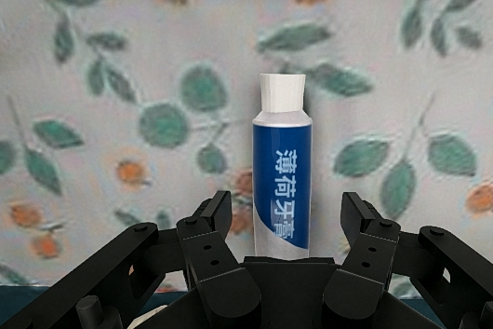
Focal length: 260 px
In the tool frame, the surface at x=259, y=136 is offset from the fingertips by 1.6 centimetres to the left, 4.0 centimetres up and 1.0 centimetres forward.
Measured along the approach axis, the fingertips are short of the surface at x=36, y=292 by 4.1 centimetres.
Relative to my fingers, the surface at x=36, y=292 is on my left.
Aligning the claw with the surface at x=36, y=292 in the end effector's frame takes 22.2 centimetres to the left and 10.4 centimetres down.
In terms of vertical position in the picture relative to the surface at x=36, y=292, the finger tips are further up.
